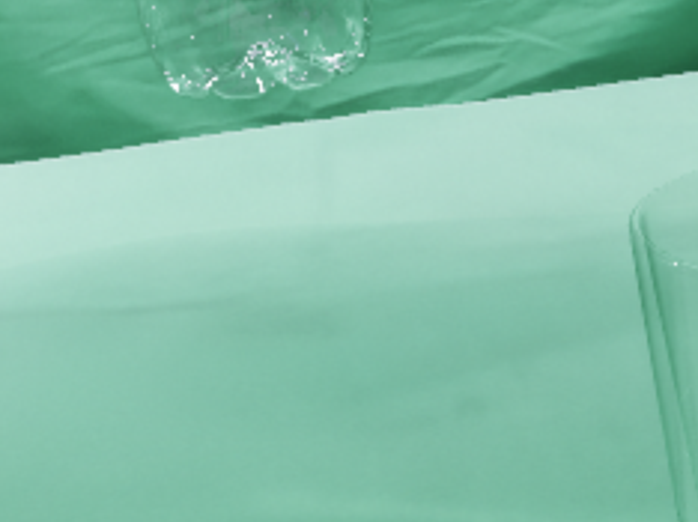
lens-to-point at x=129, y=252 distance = 51.1 cm
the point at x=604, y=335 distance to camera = 34.0 cm
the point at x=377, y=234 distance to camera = 47.9 cm
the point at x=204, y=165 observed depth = 66.3 cm
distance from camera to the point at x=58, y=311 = 44.5 cm
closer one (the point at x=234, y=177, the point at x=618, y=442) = the point at x=618, y=442
